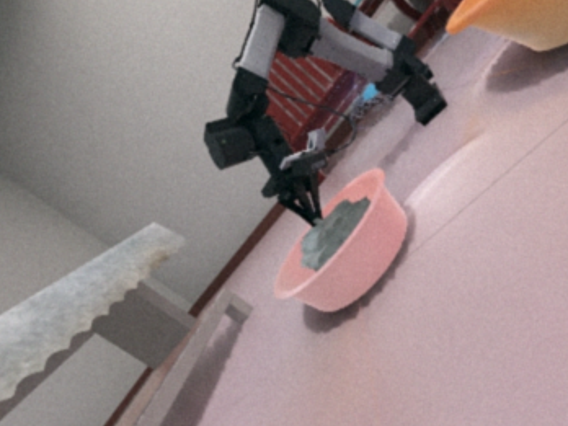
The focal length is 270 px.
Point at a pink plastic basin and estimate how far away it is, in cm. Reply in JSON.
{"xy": [359, 268], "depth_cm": 36.5}
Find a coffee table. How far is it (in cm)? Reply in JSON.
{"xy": [7, 364], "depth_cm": 42.0}
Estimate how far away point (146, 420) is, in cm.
53.3
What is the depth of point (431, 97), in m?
0.678
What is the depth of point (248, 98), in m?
0.448
